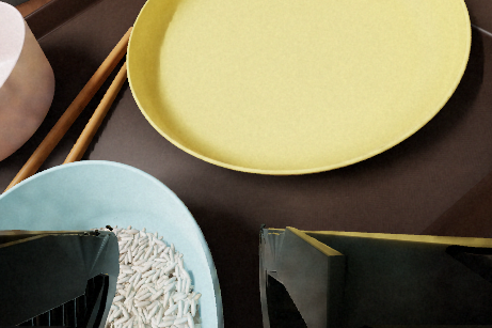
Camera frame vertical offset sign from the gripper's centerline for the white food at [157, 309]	down
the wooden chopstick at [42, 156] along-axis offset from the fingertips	4.3 inches
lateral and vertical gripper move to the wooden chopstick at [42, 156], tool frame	left by 3.8 inches; up by 0.4 inches
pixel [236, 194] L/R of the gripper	right
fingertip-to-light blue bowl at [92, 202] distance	3.3 inches
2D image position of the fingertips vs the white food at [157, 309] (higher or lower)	higher
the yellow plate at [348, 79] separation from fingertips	5.4 inches
